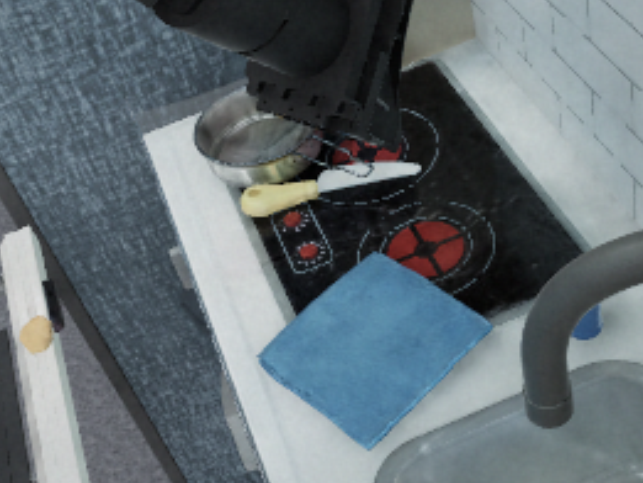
Operator: The blue napkin: how wide (cm)? Return JSON.
Robot: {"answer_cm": 11.0}
Operator: Next: the toy knife or the blue napkin, which is closer to the camera? Return JSON.
Robot: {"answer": "blue napkin"}
Operator: Is the silver metal pot farther from the camera than the tap spout, or is it the other way around? Return JSON.
Robot: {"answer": "silver metal pot"}
